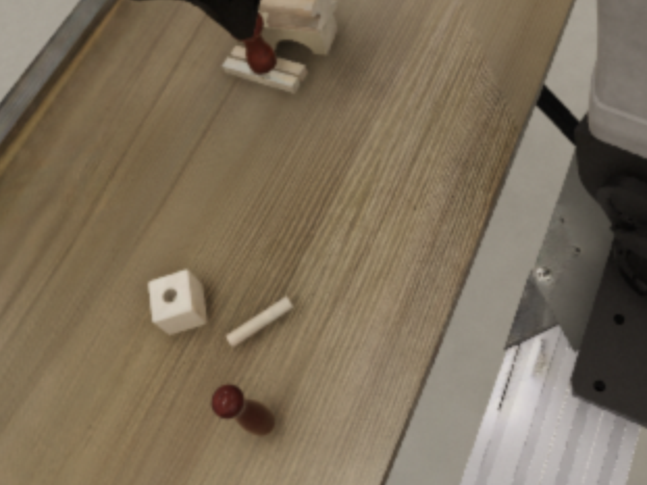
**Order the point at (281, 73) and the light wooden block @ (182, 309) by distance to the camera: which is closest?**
The light wooden block @ (182, 309)

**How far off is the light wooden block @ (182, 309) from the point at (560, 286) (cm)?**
Around 24.0cm

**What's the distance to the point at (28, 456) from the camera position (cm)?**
Around 49.3cm

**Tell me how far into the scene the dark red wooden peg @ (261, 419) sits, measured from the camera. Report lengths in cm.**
Around 43.9cm

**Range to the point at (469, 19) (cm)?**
Around 55.7cm

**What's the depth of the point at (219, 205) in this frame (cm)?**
Around 53.9cm

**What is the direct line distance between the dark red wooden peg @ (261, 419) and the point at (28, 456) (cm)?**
Around 17.1cm

